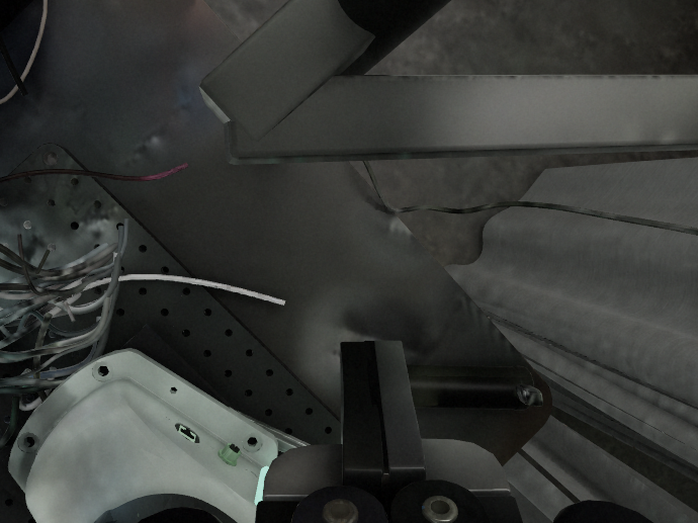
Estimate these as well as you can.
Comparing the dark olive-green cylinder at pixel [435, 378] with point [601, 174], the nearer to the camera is the dark olive-green cylinder at pixel [435, 378].
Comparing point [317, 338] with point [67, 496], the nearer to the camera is point [67, 496].
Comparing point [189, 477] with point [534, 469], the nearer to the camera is point [189, 477].
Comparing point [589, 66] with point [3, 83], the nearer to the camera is point [3, 83].
